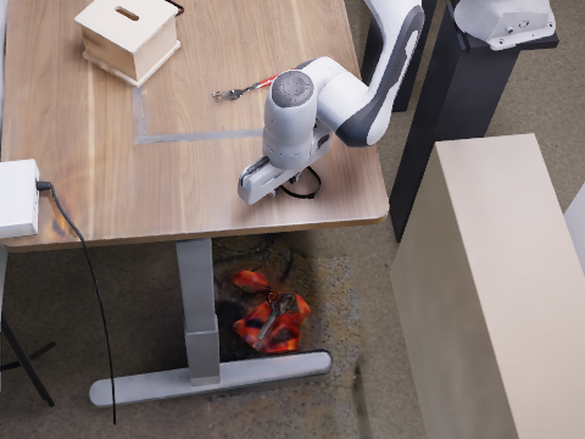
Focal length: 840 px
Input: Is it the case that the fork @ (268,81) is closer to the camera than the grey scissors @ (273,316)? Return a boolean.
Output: True
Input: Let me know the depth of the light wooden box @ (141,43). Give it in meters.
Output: 1.64 meters.
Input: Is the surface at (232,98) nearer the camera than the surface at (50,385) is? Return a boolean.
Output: True
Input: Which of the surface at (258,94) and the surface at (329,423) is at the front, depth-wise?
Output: The surface at (258,94).
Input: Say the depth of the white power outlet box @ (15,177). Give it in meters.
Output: 1.54 meters.
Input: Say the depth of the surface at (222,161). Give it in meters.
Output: 1.64 meters.
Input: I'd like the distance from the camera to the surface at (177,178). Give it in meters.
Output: 1.61 meters.
